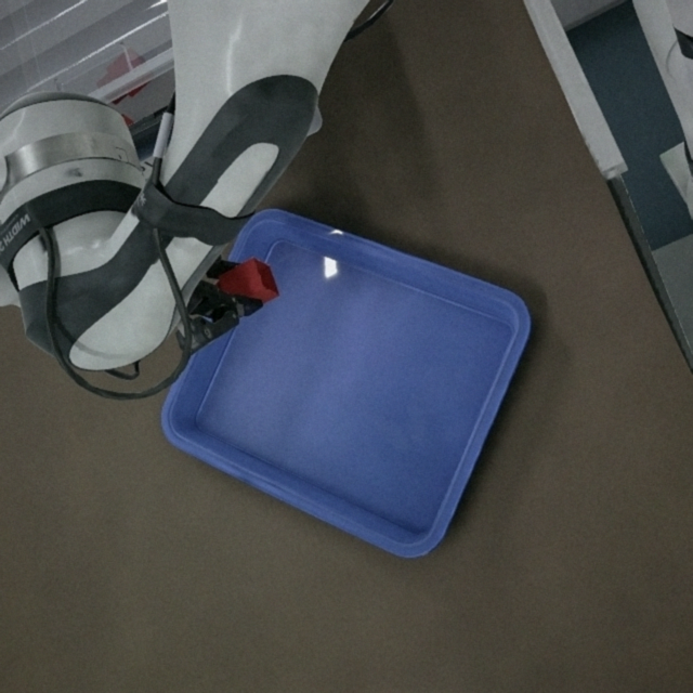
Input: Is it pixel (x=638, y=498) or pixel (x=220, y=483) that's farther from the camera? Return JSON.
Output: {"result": "pixel (x=220, y=483)"}
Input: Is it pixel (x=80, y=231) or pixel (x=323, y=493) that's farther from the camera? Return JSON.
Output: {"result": "pixel (x=323, y=493)"}
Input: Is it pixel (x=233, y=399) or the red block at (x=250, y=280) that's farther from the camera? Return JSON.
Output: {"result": "pixel (x=233, y=399)"}
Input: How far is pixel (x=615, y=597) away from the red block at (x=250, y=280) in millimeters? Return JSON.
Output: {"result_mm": 427}
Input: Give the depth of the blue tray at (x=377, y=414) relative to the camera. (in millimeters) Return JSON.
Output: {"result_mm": 1138}
